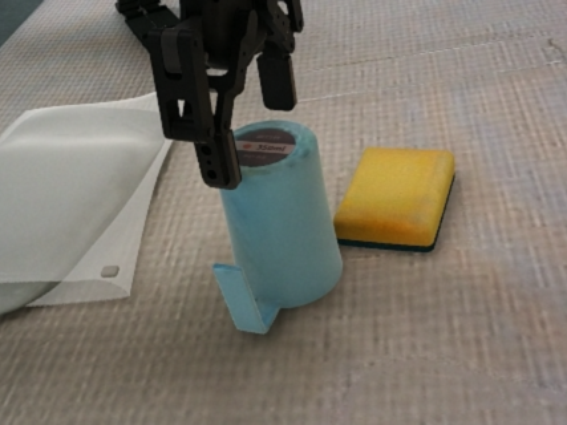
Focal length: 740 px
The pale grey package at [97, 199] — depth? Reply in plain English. 58.7 centimeters from the camera.
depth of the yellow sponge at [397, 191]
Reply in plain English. About 54.2 centimeters from the camera.
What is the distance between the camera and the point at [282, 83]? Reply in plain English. Around 48.7 centimeters.
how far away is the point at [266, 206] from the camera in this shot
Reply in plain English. Roughly 45.6 centimeters from the viewpoint.
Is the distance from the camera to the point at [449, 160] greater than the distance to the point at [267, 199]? Yes.
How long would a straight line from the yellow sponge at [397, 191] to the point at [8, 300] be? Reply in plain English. Approximately 29.2 centimeters.
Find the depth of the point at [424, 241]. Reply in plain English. The depth is 51.8 centimeters.
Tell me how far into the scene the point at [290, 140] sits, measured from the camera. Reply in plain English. Estimated at 47.0 centimeters.
